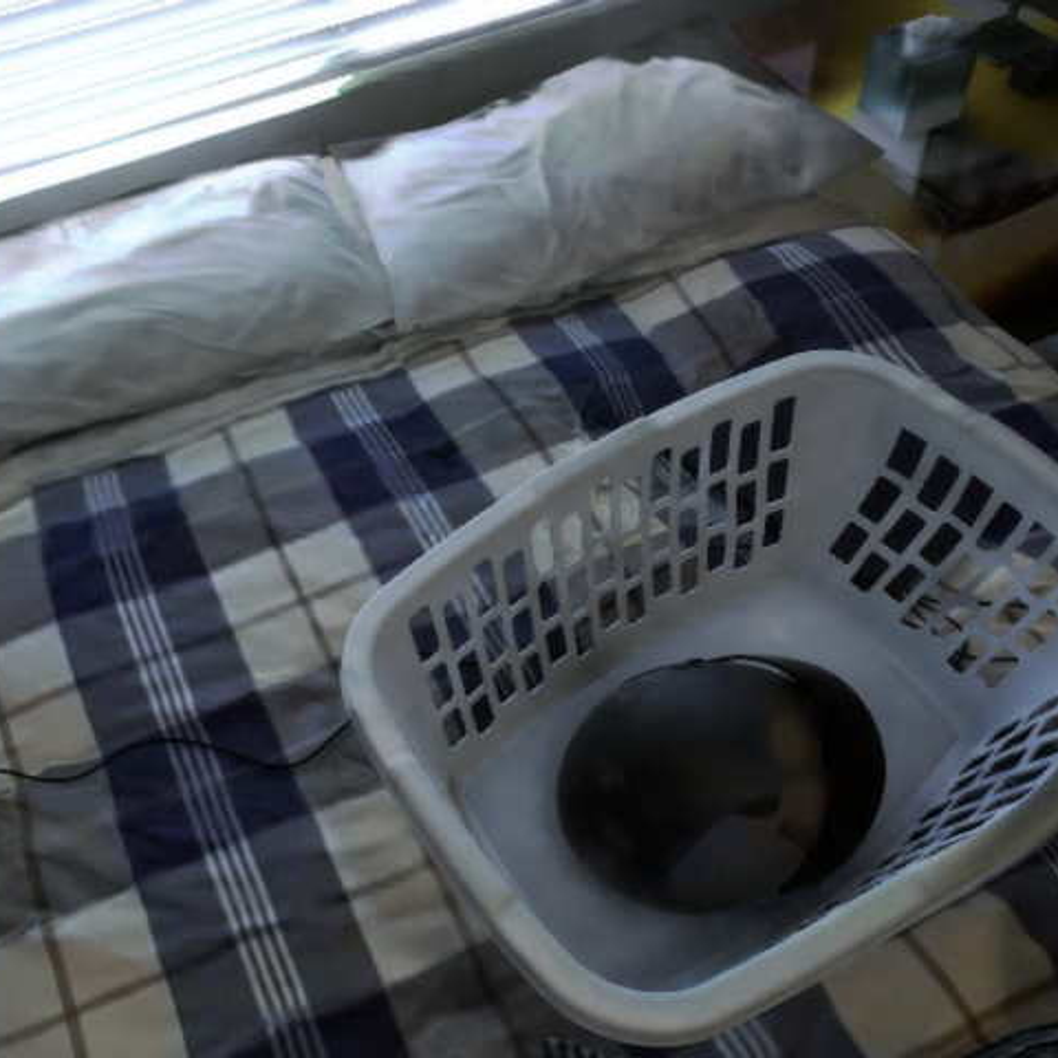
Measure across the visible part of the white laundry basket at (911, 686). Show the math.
Real size ≈ 43.9 cm
Edges: (629, 423), (919, 918)
Size in the image = √((919 − 629)² + (918 − 423)²) = 574 px
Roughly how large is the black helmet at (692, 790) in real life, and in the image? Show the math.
Real size ≈ 27.7 cm
Edges: (560, 824), (881, 743)
Size in the image = √((881 − 560)² + (824 − 743)²) = 331 px
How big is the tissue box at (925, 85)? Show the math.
Real size ≈ 15.1 cm
Edges: (866, 67), (964, 97)
Size in the image = √((964 − 866)² + (97 − 67)²) = 102 px
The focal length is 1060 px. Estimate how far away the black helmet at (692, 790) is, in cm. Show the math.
Distance = focal length × real size / size in the image = 1060 × 27.7 / 331 = 88.7 cm
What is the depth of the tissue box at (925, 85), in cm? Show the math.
Distance = focal length × real size / size in the image = 1060 × 15.1 / 102 = 156.9 cm
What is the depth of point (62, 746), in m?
1.031
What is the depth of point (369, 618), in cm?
81.1
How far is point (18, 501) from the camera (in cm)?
123.1
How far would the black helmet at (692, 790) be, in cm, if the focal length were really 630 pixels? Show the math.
Distance = focal length × real size / size in the image = 630 × 27.7 / 331 = 52.7 cm
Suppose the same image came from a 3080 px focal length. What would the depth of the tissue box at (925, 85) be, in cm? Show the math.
Distance = focal length × real size / size in the image = 3080 × 15.1 / 102 = 456.0 cm
